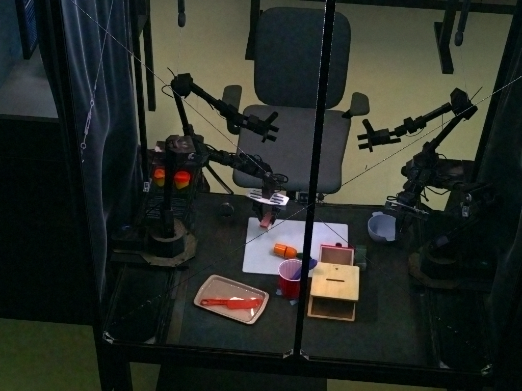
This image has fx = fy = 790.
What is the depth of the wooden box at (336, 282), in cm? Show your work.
Real size ≈ 15.1 cm
Edge pixels: (311, 280), (358, 285)
Size in the image = √((358 - 311)² + (285 - 280)²) = 47 px
Depth = focal length × real size / size in the image = 790 × 15.1 / 47 = 253.8 cm
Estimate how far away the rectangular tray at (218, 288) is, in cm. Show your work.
Real size ≈ 22.9 cm
Edge pixels: (200, 287), (263, 310)
Size in the image = √((263 - 200)² + (310 - 287)²) = 67 px
Depth = focal length × real size / size in the image = 790 × 22.9 / 67 = 270.0 cm
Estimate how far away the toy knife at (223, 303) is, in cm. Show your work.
Real size ≈ 19.2 cm
Edge pixels: (201, 304), (259, 303)
Size in the image = √((259 - 201)² + (304 - 303)²) = 58 px
Depth = focal length × real size / size in the image = 790 × 19.2 / 58 = 261.5 cm
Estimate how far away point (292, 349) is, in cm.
239.6
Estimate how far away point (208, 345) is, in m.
2.455
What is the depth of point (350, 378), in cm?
247.3
